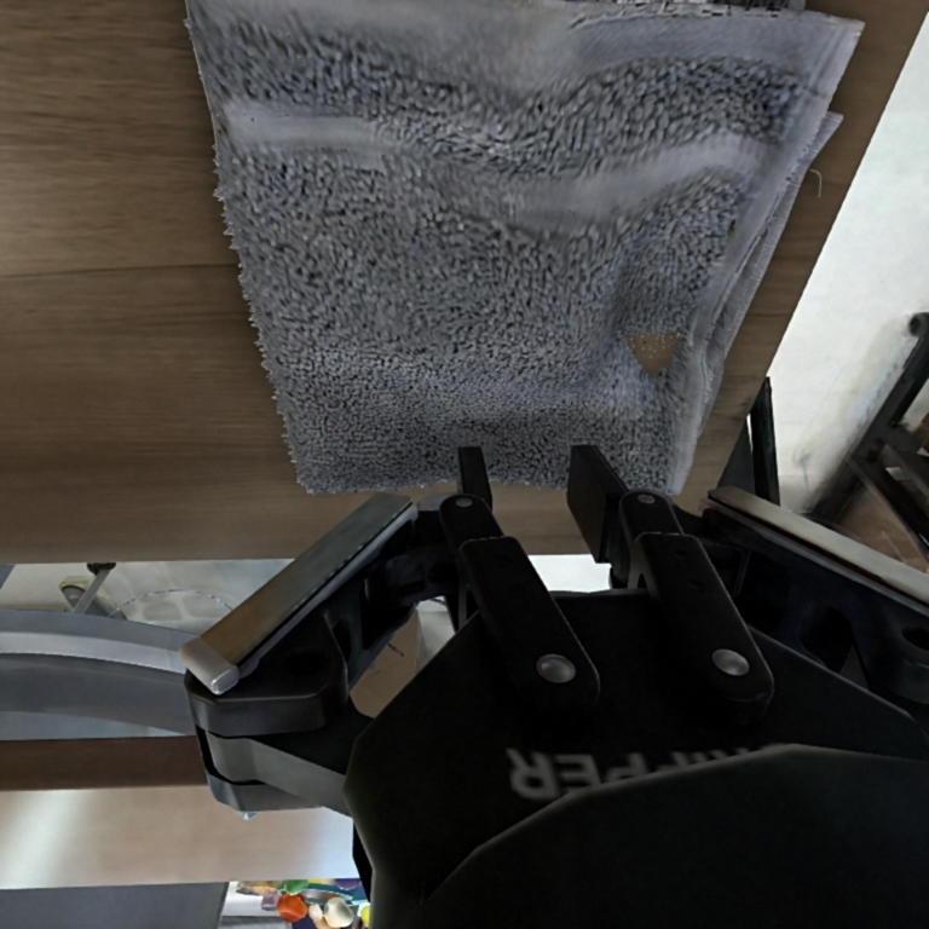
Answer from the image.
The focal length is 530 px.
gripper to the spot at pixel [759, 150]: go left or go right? right
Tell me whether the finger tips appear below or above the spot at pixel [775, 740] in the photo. above
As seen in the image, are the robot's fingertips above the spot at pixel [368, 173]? no
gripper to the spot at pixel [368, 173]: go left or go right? left
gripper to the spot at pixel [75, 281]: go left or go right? left
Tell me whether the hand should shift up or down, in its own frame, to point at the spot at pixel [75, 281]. up
